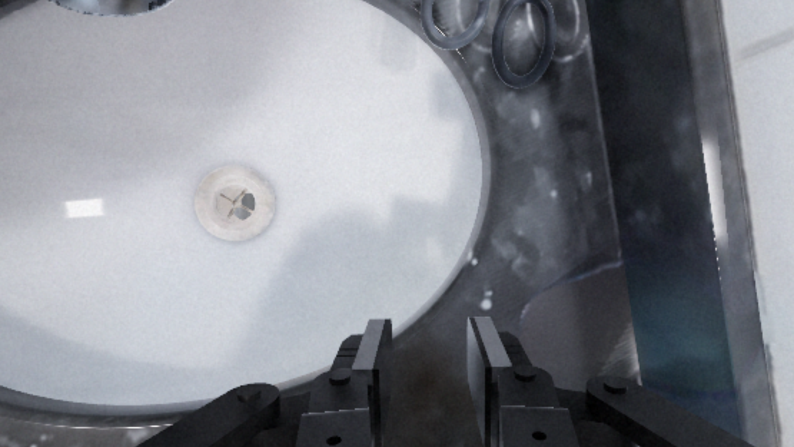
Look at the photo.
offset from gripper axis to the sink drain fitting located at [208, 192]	Left 160 millimeters and up 25 millimeters
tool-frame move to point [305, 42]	Left 79 millimeters, up 127 millimeters and forward 208 millimeters
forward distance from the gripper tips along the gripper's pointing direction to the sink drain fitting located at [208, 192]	227 millimeters
